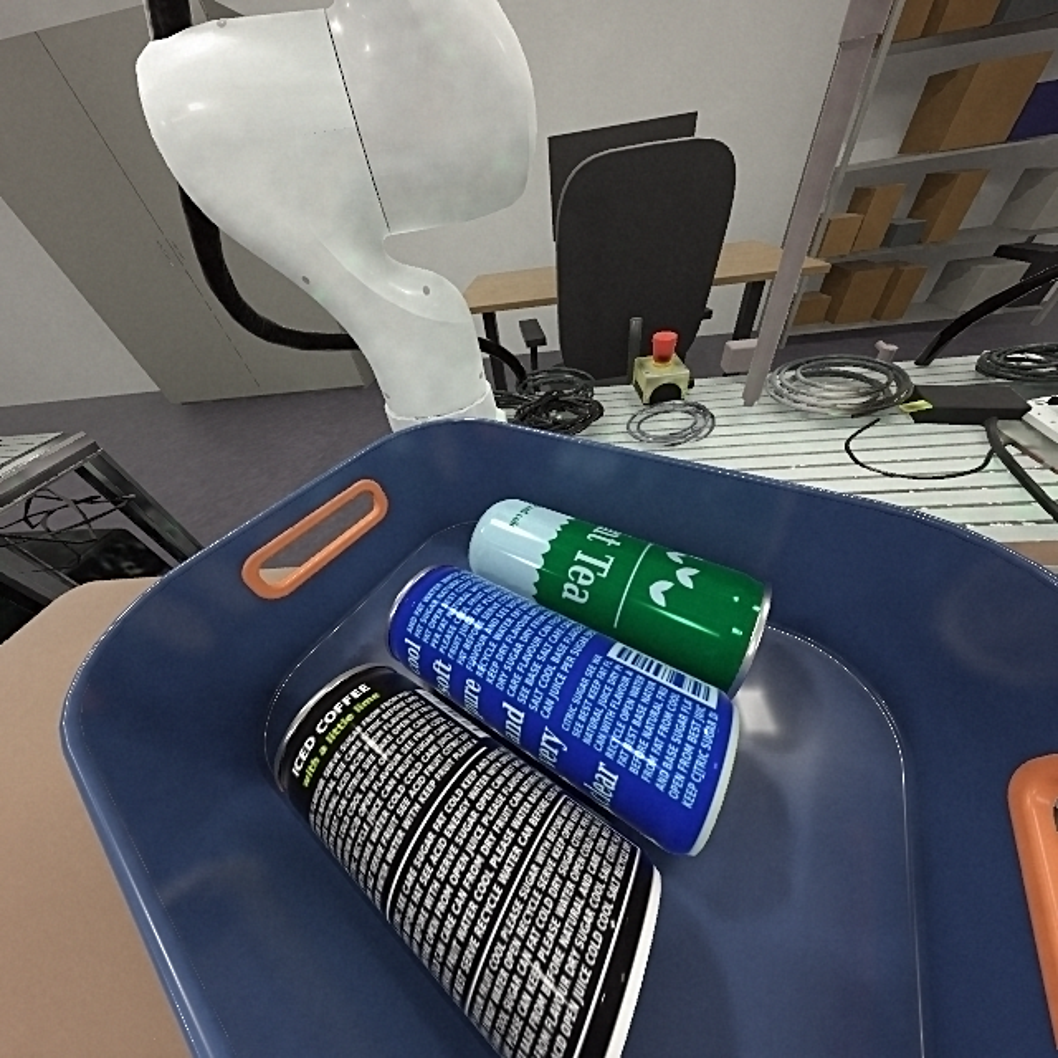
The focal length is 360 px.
<question>Could you tell me the width of the blue can located at [534, 690]? Measure in centimetres. Number only.</question>
<answer>5.0</answer>
<question>What is the longest dimension of the blue can located at [534, 690]? Measure in centimetres. Number only.</question>
<answer>13.3</answer>
